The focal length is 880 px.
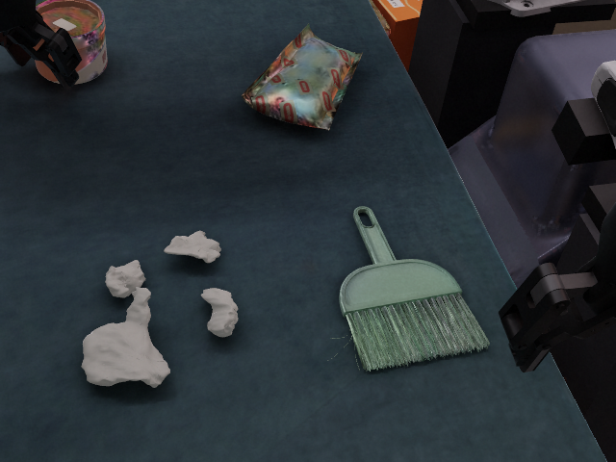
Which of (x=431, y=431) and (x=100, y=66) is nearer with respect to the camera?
(x=431, y=431)

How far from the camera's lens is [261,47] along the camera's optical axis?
1.091m

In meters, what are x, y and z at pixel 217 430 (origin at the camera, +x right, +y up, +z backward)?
(-0.075, -0.164, -0.719)

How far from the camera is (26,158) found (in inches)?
36.24

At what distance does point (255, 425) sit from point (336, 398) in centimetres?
7.4

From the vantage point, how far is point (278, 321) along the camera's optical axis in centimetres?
80.1

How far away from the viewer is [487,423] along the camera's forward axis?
74.6 cm

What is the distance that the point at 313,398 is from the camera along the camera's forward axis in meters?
0.748

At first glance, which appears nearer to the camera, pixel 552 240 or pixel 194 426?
pixel 194 426

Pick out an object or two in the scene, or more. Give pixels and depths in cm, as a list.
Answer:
- packet (316, 93): 98.3 cm
- paper scrap (131, 341): 73.8 cm
- broom (380, 291): 82.6 cm

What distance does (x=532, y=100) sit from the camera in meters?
1.089

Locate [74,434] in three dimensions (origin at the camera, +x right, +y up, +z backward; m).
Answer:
(-0.188, -0.164, -0.706)

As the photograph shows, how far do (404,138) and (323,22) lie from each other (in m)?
0.238

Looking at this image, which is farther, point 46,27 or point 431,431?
point 46,27

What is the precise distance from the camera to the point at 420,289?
0.832 metres

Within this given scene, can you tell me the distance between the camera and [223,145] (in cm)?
96.0

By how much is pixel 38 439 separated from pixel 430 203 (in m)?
0.455

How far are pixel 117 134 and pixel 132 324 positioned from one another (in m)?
0.285
